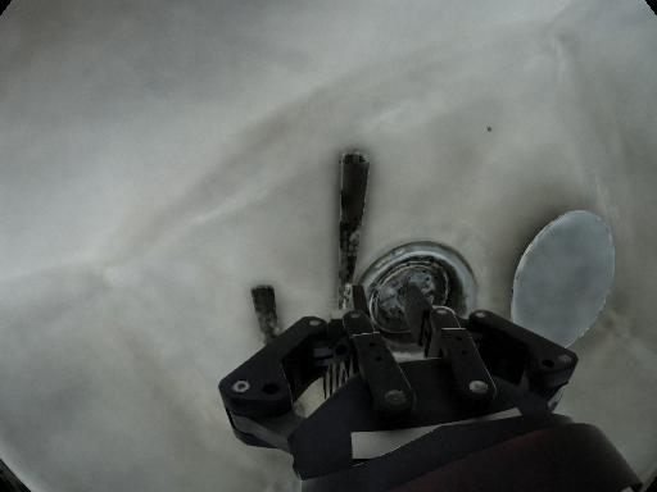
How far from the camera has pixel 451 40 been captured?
5.35 inches

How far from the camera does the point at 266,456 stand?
25.9 centimetres

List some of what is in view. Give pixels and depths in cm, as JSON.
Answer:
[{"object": "round dish", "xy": [574, 253], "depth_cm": 19.4}, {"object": "small fork", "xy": [258, 294], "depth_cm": 21.5}, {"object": "large fork", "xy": [352, 218], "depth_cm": 19.8}]

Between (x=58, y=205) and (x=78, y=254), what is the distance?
9.0 cm

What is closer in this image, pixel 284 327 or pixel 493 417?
pixel 493 417

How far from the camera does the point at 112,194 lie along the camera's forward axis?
0.122 metres

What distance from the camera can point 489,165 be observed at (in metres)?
0.190

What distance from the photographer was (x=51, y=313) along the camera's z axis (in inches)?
5.41

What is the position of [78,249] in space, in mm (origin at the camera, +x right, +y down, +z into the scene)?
(-184, 2, 145)

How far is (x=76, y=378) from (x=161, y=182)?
6.88 inches

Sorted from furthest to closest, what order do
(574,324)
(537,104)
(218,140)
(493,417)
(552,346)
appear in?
1. (574,324)
2. (537,104)
3. (218,140)
4. (552,346)
5. (493,417)

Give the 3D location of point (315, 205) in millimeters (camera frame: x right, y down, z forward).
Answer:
(-10, -30, 205)

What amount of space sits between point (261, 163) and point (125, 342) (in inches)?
8.14

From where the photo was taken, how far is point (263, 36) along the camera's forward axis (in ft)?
0.262

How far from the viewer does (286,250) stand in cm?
21.2

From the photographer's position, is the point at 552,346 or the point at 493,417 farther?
the point at 552,346

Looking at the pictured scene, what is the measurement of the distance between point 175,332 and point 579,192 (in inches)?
16.35

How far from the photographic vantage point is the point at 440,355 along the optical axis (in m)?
0.097
